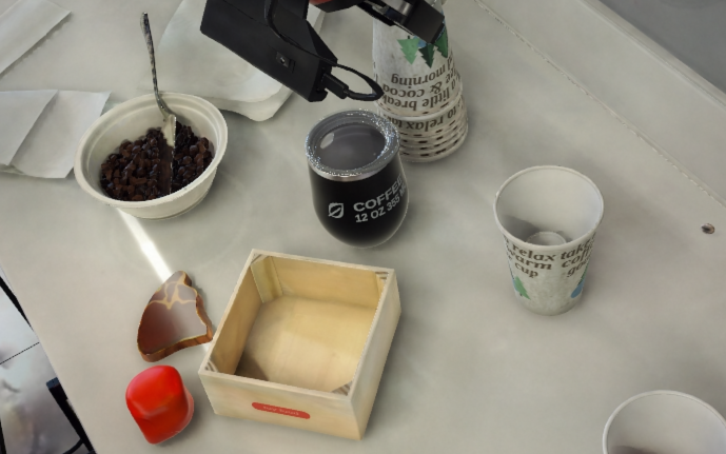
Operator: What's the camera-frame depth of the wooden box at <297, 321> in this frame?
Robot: Around 38.2 inches.
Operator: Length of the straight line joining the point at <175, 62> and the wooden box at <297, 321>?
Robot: Around 15.4 inches.
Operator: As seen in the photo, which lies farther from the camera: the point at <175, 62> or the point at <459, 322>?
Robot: The point at <175, 62>.
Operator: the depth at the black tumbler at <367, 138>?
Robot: Around 37.8 inches.
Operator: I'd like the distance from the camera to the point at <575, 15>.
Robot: Around 42.1 inches.
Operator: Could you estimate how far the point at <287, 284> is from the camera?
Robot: Around 38.5 inches.
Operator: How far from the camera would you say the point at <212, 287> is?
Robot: Around 40.0 inches.
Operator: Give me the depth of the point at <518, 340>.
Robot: Around 36.7 inches.
